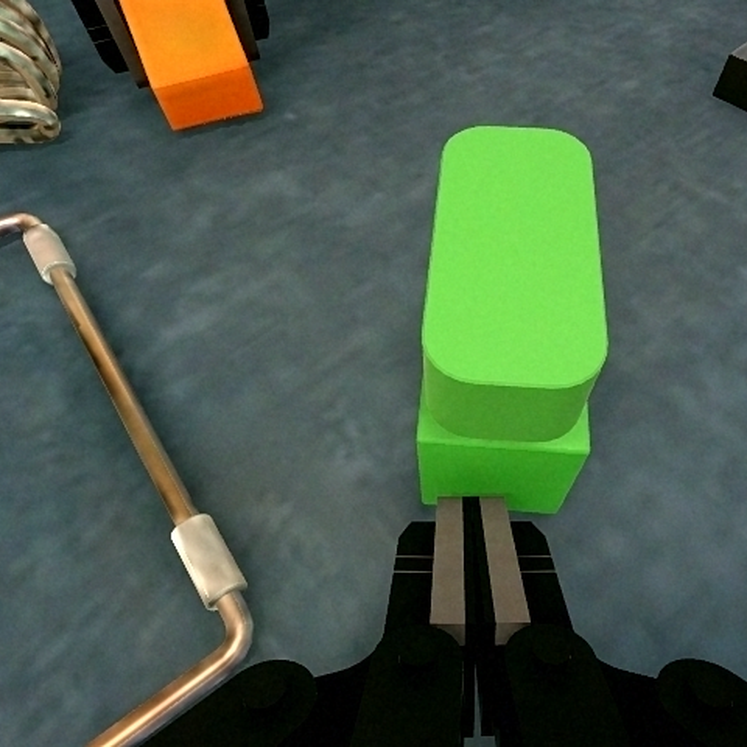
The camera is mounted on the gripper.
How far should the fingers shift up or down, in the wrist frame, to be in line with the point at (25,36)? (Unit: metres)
up: 0.113 metres
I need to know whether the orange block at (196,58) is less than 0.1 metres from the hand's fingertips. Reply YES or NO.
NO
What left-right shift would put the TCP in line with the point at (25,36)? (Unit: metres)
left: 0.141 metres
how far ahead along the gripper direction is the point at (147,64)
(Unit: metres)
0.109 metres
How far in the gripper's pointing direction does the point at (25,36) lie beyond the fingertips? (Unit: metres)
0.117 metres
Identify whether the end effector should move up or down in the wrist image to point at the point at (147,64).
up
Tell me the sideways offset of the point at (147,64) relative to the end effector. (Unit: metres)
left: 0.100 metres
